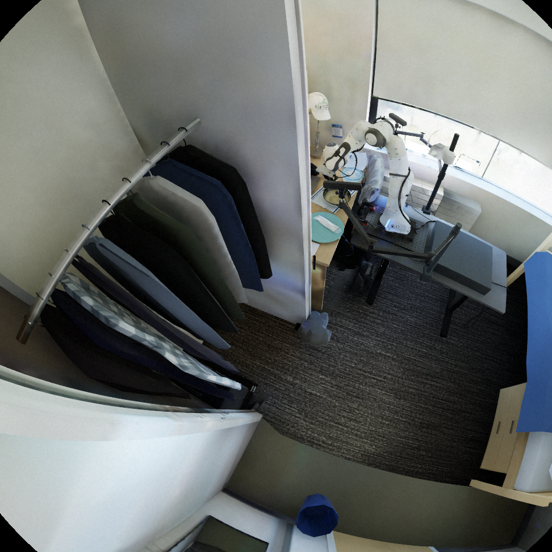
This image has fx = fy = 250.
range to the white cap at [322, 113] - 1.6m
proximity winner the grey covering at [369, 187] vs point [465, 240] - point [465, 240]
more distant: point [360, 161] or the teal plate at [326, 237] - point [360, 161]
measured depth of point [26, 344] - 0.4m
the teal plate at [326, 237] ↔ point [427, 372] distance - 1.4m
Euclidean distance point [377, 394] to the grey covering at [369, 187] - 1.6m
